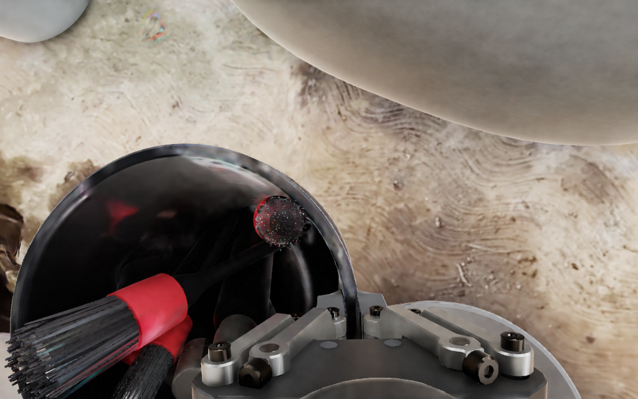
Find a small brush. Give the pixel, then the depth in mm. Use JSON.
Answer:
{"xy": [289, 219], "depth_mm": 189}

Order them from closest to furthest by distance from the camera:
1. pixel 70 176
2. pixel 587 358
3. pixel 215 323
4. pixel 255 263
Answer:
pixel 215 323 → pixel 255 263 → pixel 587 358 → pixel 70 176

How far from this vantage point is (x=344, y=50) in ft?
0.986

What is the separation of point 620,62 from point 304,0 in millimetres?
171

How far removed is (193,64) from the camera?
1.597ft

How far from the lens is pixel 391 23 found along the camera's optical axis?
249 millimetres

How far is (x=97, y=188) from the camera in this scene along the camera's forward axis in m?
0.213

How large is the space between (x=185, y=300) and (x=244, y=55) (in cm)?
31.3

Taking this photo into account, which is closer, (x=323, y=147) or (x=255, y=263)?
(x=255, y=263)

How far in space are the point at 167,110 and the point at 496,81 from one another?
13.93 inches

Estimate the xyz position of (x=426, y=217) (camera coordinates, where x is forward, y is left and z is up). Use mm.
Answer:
(439, -106, -18)

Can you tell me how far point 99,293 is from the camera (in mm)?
267

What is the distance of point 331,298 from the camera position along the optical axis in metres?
0.191

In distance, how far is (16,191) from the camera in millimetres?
505

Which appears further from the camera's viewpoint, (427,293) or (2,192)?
(2,192)

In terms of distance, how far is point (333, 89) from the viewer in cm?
46.2

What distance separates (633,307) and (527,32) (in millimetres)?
320

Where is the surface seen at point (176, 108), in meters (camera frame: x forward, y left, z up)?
(0.485, 0.155, 0.099)
